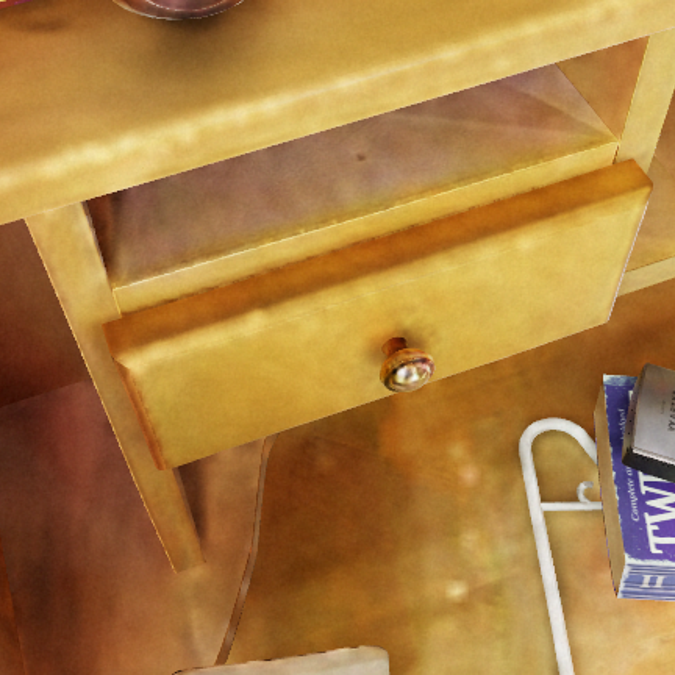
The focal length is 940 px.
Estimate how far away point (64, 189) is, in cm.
20.1
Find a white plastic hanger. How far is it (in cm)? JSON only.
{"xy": [583, 503], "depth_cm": 52.4}
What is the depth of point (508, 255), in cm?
34.5
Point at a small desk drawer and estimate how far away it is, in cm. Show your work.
Position in the image: (383, 314)
Opposite edges: (129, 398), (635, 240)
Apparent span = sqrt((635 - 129)^2 + (398 - 240)^2) = 530 px
Real span: about 20.2 cm
Distance = focal length * real span / apparent span = 940 * 20.2 / 530 = 35.8 cm
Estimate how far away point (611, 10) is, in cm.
21.0
